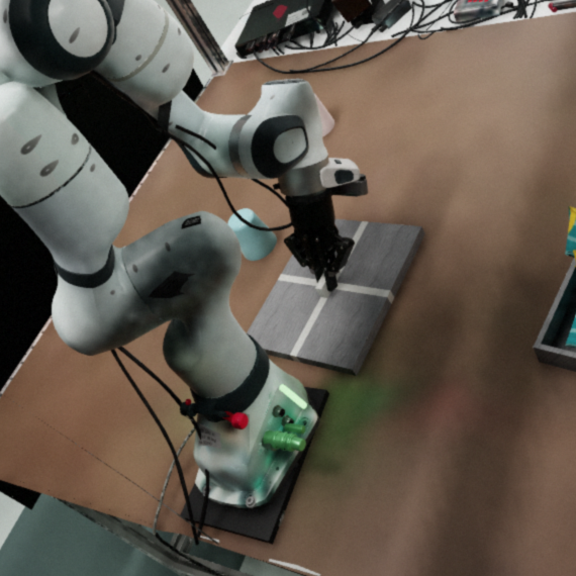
distance from camera to the spot at pixel (140, 574)? No need to be exact. Tell me briefly. Around 199 centimetres.
Depth check: is the spot at pixel (487, 11) in front of the spot at pixel (318, 439) from the camera's point of view? Answer yes or no. no
Checking: how far is the spot at pixel (567, 264) from my camera right now? No need to be exact. Tell me briefly. About 109 centimetres from the camera.
